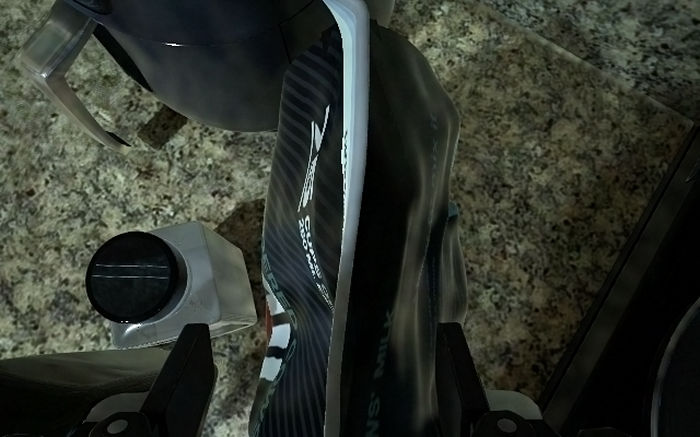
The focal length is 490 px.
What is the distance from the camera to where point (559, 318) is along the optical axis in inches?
17.47

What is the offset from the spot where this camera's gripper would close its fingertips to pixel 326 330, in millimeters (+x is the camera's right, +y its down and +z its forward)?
(-2, 13, 65)

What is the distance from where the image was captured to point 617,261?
0.455m

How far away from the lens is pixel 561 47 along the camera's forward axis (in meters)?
0.503

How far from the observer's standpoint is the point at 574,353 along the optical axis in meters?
0.426

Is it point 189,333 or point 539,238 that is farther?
point 539,238

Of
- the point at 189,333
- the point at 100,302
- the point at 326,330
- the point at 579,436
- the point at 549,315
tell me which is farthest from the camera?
the point at 549,315

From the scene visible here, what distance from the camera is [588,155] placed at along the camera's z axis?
477mm

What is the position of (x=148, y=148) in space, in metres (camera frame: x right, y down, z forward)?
(-0.199, -0.069, 0.485)

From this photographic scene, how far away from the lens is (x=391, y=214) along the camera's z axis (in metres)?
0.171

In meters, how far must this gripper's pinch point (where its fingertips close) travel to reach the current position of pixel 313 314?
0.082

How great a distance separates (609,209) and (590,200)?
0.77 inches

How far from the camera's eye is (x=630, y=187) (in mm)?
470

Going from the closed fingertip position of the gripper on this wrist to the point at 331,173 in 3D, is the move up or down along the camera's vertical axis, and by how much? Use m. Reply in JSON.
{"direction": "up", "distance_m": 0.055}

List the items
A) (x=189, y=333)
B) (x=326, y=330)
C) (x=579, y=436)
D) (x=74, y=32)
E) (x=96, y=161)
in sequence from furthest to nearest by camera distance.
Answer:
(x=96, y=161) > (x=74, y=32) > (x=326, y=330) > (x=189, y=333) > (x=579, y=436)

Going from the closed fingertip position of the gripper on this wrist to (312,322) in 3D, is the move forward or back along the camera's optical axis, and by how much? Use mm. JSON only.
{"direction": "forward", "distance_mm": 83}

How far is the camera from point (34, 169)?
0.482 meters

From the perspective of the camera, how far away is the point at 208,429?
0.427m

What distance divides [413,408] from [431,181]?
0.319ft

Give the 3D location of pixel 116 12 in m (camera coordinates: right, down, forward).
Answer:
(-0.141, -0.125, 0.298)

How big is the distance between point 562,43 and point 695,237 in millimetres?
224

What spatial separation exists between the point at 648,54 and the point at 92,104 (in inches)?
20.97

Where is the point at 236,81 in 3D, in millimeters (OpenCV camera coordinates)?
(-83, -101, 362)

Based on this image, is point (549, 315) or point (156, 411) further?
point (549, 315)

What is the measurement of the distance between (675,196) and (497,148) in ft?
0.514

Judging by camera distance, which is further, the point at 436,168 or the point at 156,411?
the point at 436,168

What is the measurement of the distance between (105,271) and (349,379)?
0.199 metres
